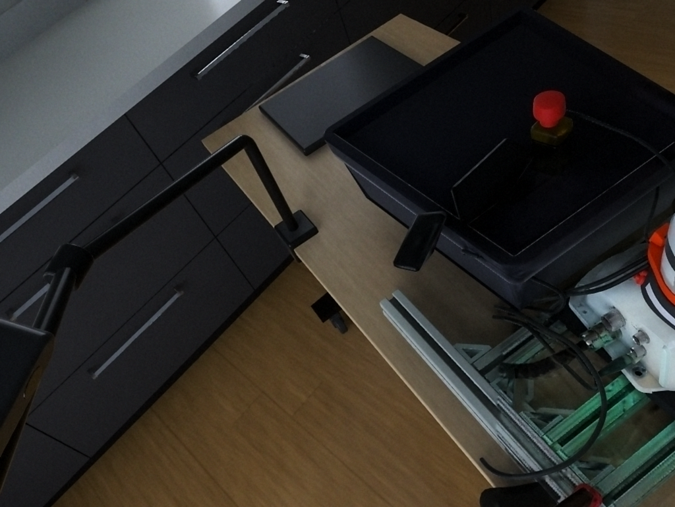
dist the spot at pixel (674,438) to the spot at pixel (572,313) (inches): 7.3
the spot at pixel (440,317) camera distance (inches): 34.6
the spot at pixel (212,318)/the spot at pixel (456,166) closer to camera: spot at pixel (456,166)
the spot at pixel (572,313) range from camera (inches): 30.0
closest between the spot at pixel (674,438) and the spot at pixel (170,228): spot at pixel (674,438)
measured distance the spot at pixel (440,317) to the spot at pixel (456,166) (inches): 9.3
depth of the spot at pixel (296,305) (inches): 76.0
